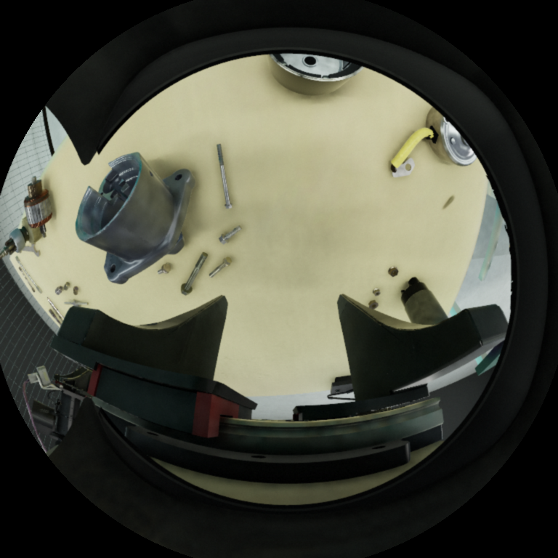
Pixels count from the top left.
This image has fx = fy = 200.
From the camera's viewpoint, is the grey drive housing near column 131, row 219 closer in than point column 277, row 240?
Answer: Yes.
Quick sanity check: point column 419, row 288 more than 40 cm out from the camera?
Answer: No.
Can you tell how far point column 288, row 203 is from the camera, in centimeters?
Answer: Maybe 19.1 cm.
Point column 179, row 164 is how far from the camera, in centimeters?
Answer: About 16.2 cm.
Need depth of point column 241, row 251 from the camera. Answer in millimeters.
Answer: About 228 mm.
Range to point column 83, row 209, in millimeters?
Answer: Depth: 99 mm.
